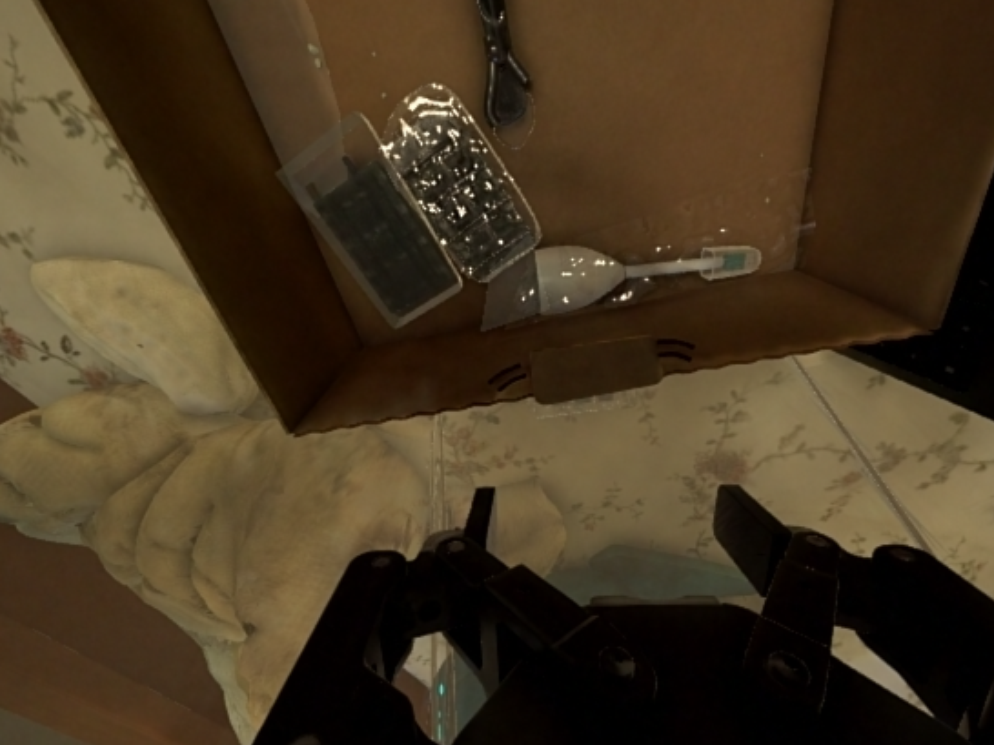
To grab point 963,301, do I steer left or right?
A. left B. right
B. right
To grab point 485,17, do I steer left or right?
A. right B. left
B. left
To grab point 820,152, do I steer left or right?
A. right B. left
A. right
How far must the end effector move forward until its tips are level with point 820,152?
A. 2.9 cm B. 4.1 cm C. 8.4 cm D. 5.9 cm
C. 8.4 cm
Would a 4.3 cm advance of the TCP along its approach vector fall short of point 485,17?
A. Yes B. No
A. Yes
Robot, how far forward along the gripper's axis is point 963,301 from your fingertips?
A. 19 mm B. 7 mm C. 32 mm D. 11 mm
C. 32 mm
